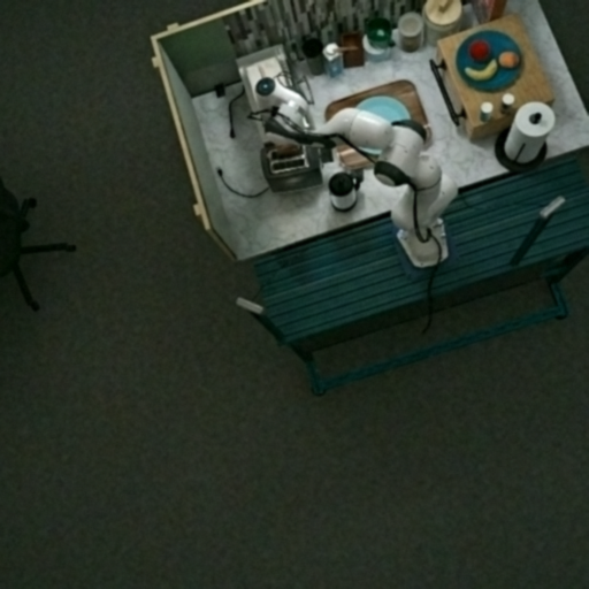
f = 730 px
Q: What's the depth to the blue bottle at pixel (x=334, y=62)? A rough figure will do.
A: approx. 3.0 m
Q: Let me know the depth of the wooden bread box at pixel (x=533, y=86). A rough figure will do.
A: approx. 2.8 m
Q: The red apple at pixel (x=480, y=46) vs pixel (x=509, y=311), which is nearer the lens?
A: the red apple at pixel (x=480, y=46)
Q: What's the depth of the green mug at pixel (x=374, y=28) in this frame? A rough figure will do.
A: approx. 3.0 m
Q: Please compute the straight-line distance between the green mug at pixel (x=374, y=28) and the wooden bread box at pixel (x=533, y=86). A rough figure will do.
A: approx. 0.7 m
Q: The blue plate at pixel (x=502, y=73) to pixel (x=509, y=311), how far? A rough figure will do.
A: approx. 1.3 m
Q: Depth to pixel (x=524, y=463), please. A rough figure will do.
A: approx. 3.5 m
